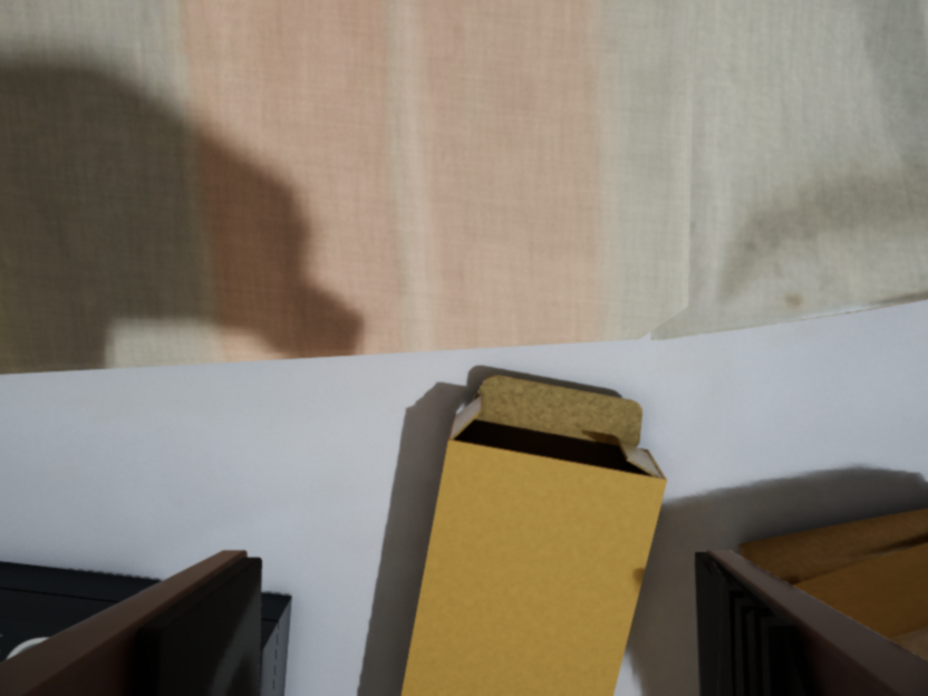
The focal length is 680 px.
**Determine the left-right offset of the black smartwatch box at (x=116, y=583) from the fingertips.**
left 19.2cm

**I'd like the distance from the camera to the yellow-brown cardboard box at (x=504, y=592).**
about 31.8cm

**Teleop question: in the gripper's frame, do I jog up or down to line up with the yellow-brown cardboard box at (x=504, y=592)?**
down

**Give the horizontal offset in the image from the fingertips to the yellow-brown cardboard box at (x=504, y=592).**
right 0.8cm

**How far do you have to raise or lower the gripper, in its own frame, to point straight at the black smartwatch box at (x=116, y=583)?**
down 6.1cm

